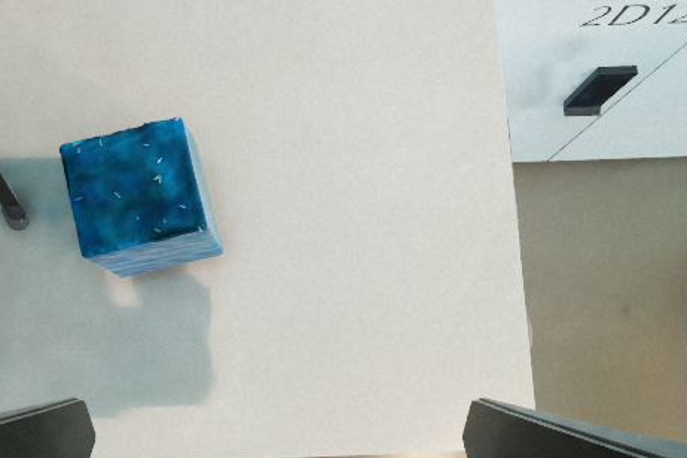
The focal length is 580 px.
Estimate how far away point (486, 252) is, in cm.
32.3
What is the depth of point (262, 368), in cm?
31.3
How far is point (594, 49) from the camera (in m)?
0.713
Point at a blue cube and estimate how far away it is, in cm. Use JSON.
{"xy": [158, 223], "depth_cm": 26.3}
